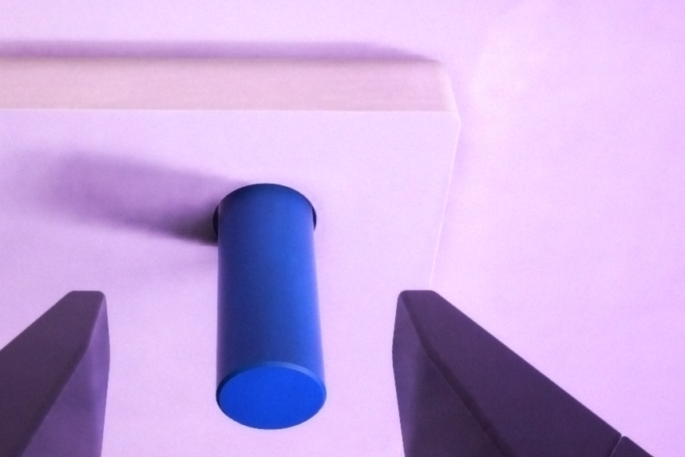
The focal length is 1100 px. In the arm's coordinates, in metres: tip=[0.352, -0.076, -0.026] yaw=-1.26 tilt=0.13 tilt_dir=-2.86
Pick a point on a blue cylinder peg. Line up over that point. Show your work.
Blue cylinder peg: at (282, 240)
Where the gripper would land: (246, 9)
Gap right in the image ≈ 0.006 m
Gap up in the image ≈ -0.026 m
Image right, in the arm's axes = (cos(yaw), sin(yaw)) = (cos(-1.26), sin(-1.26)) = (0.306, -0.952)
Image up, in the arm's axes = (-sin(yaw), cos(yaw)) = (0.952, 0.306)
Move = gap right · image right + gap up · image up = 0.006 · (0.306, -0.952) + (-0.026) · (0.952, 0.306) = (-0.023, -0.014) m
Target = tip + move = (0.352, -0.076) + (-0.023, -0.014) = (0.329, -0.090) m
Length of the move = √((-0.023)² + (-0.014)²) = 0.027 m
Lined up to begin with (within 0.02 m)? 0.027 ≥ 0.02, so no
